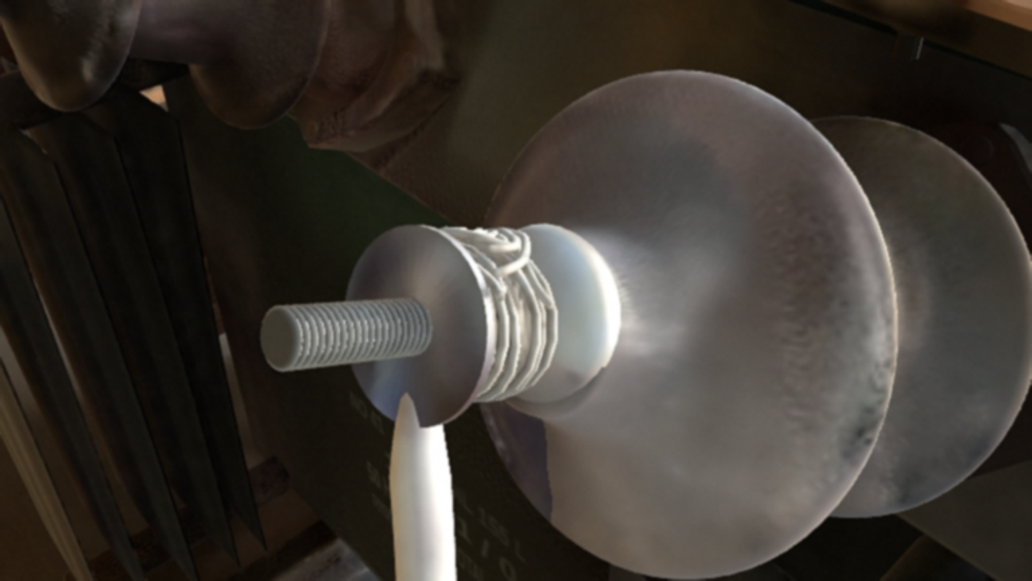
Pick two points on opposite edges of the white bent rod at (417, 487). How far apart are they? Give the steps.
Physical size ≈ 1.3 cm
Endpoints: (389, 489), (451, 485)
Size in the image = √((451 - 389)² + (489 - 485)²) = 62 px
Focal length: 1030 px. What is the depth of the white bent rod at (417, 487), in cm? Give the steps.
Distance from the camera = focal length × physical size / size in the image = 1030 × 1.3 / 62 = 21.6 cm
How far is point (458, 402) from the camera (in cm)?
20.4
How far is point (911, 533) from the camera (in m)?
0.531
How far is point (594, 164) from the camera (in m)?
0.268
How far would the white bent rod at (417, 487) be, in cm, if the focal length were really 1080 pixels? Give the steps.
Distance from the camera = focal length × physical size / size in the image = 1080 × 1.3 / 62 = 22.6 cm
